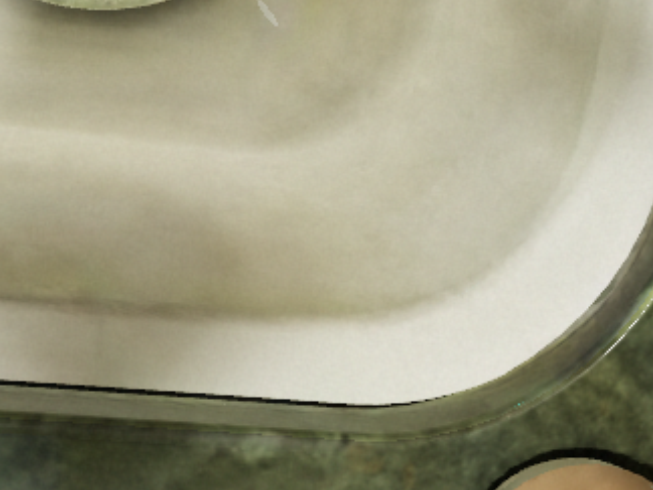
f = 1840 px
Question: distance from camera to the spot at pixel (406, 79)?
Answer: ~63.6 cm

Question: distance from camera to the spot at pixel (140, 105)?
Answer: ~64.5 cm

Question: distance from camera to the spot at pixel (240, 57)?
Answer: ~66.4 cm

